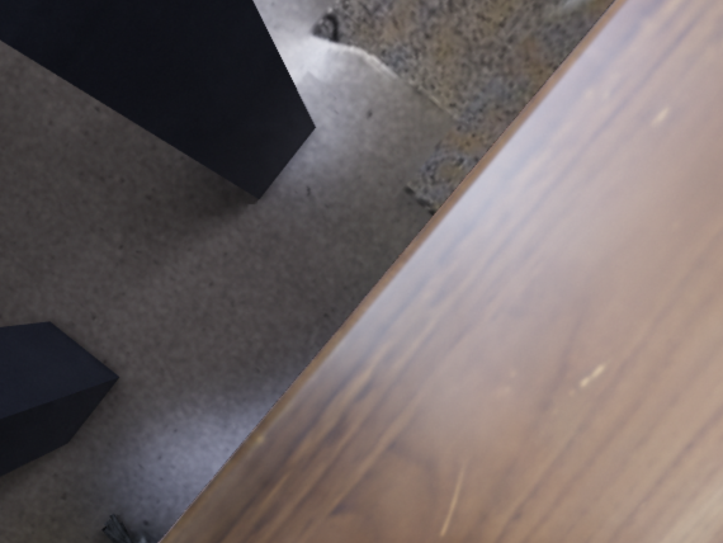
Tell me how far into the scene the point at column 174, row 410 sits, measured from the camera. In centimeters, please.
107.1
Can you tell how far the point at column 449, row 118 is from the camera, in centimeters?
105.8
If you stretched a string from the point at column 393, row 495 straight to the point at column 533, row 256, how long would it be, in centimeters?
7.8
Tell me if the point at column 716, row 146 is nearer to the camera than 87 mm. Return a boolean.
False
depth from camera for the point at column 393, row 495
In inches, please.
7.3
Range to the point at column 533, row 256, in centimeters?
18.5
